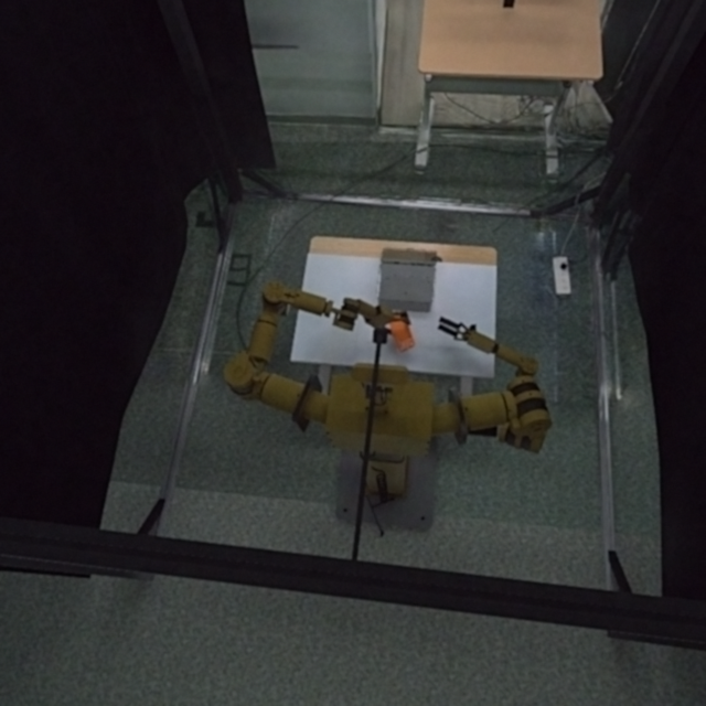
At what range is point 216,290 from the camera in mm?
3294

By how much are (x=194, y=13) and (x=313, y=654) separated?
275.2 centimetres

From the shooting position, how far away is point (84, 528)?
78.1cm

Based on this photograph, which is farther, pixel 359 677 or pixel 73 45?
pixel 359 677

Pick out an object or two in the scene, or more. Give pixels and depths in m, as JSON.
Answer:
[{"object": "transparent grey box", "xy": [387, 295], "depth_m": 2.555}, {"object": "white power strip", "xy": [562, 266], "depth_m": 3.196}]

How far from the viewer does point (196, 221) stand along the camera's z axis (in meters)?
3.513

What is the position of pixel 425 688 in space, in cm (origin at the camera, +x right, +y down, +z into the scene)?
(30.3, 140.6, 257.0)

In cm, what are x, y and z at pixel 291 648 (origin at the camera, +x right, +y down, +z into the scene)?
(-26.6, 128.0, 266.2)

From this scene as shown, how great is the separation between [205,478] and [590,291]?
2.155 meters

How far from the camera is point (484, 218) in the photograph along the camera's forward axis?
3387mm

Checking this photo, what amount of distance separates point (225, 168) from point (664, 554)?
9.102ft

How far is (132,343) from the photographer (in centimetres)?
285.8

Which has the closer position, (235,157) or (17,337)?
(17,337)

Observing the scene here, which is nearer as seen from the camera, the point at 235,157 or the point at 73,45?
the point at 73,45

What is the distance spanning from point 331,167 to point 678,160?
1.835 meters

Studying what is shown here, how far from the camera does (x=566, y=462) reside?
9.422ft

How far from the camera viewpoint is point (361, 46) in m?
3.155

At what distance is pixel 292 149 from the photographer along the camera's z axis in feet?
11.987
